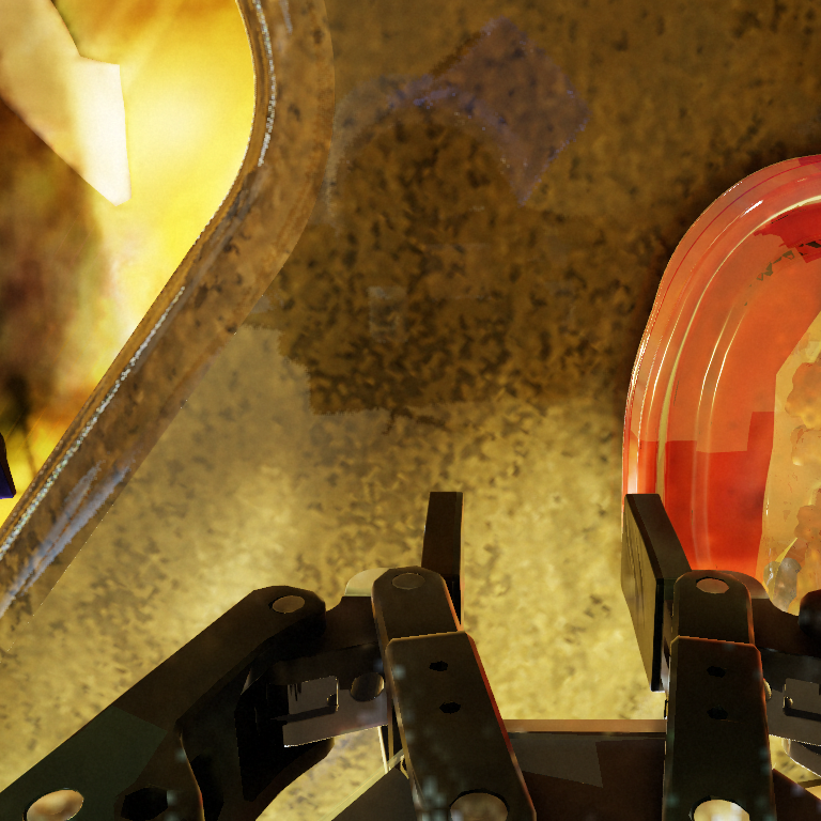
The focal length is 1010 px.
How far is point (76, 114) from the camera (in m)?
1.08
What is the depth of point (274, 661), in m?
0.14
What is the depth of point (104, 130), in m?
1.09
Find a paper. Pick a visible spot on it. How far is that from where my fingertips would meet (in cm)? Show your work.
Where the fingertips would meet: pixel (543, 534), depth ≈ 20.6 cm
Paper: pixel (80, 120), depth ≈ 108.0 cm
Forward = object depth - fingertip depth = 108.0 - 20.6 = 87.4 cm
Right of the fingertips ≈ -44.5 cm
Down from the fingertips ≈ -33.6 cm
Straight-line distance = √(forward² + right² + down²) = √(87.4² + (-44.5)² + (-33.6)²) = 103.7 cm
